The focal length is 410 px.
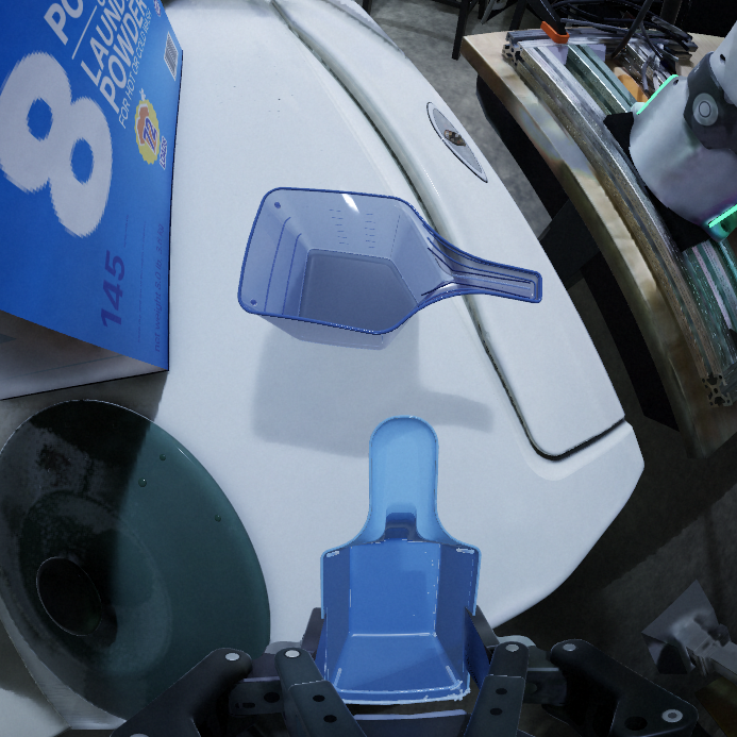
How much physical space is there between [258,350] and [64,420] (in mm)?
143

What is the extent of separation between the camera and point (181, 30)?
0.27 metres

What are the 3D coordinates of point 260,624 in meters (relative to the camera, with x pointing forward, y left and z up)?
(0.201, 0.063, -0.148)

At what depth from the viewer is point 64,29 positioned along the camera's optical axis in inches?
3.99

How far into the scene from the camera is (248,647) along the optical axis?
197mm

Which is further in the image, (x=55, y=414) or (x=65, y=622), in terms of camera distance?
(x=55, y=414)

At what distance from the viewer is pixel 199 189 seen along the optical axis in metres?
0.24

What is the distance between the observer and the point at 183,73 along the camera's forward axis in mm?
257

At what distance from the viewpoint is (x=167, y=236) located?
0.23 m

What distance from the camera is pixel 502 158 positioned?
1.26 metres

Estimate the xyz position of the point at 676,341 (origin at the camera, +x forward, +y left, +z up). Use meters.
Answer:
(0.352, -0.328, 0.026)

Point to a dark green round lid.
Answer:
(110, 582)

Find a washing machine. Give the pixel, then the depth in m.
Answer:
(555, 369), 0.265 m

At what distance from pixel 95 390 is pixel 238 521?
0.13 meters

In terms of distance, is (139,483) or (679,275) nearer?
(139,483)

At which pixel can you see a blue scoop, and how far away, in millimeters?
(317, 266), 232 millimeters

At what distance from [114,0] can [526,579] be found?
41.9cm

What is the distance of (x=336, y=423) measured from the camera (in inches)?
8.73

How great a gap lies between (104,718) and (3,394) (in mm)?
264

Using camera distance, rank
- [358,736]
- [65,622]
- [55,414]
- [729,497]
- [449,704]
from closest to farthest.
[358,736] < [65,622] < [55,414] < [449,704] < [729,497]
